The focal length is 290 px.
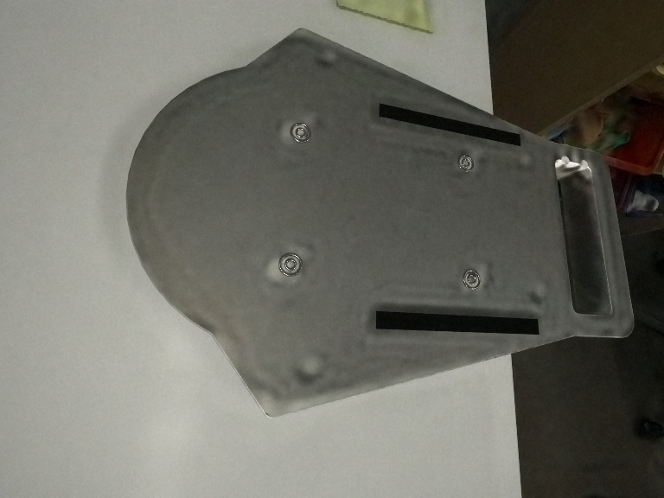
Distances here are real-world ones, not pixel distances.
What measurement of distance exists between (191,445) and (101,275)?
8.5 centimetres

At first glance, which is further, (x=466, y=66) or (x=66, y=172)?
(x=466, y=66)

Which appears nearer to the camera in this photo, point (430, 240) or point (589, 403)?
point (430, 240)

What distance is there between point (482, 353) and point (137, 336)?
0.537 ft

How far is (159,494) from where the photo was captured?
122mm

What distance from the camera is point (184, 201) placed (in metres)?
0.127

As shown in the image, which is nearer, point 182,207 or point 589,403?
point 182,207

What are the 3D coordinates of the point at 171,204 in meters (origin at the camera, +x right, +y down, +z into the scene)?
(-0.068, -0.019, 0.125)

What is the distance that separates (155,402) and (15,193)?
112mm

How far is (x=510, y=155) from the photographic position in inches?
7.00

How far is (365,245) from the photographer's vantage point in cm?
14.3

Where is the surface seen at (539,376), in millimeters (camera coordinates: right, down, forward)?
(727, 448, 1033)

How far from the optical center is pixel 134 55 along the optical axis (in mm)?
155

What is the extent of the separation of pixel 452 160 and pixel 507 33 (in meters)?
0.730

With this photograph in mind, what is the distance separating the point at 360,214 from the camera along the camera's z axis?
146 millimetres

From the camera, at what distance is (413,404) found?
0.155 meters

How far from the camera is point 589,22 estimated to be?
484 mm

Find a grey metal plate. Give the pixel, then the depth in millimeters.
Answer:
[387, 269], 144 millimeters
